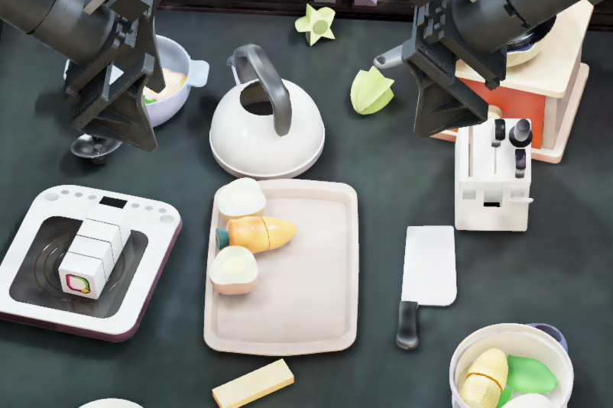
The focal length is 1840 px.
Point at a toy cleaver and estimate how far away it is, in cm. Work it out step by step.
Location: (439, 264)
Opposite edges: (402, 285), (456, 290)
Size in pixels = √((456 − 402)² + (290 − 285)²) = 54 px
Actual size ≈ 5.4 cm
Depth = focal length × actual size / size in pixels = 1840 × 5.4 / 54 = 184.0 cm
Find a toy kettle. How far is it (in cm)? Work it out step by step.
Location: (282, 122)
Opposite edges: (227, 92), (305, 171)
Size in pixels = √((305 − 227)² + (171 − 92)²) = 111 px
Actual size ≈ 11.7 cm
Depth = focal length × actual size / size in pixels = 1840 × 11.7 / 111 = 193.9 cm
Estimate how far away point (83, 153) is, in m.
1.95
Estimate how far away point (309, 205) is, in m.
1.92
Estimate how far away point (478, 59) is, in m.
1.56
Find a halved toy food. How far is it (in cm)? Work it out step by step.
Location: (228, 269)
Opposite edges: (209, 269), (257, 269)
Size in pixels = 257 − 209 = 48 px
Actual size ≈ 4.8 cm
Depth = focal length × actual size / size in pixels = 1840 × 4.8 / 48 = 184.0 cm
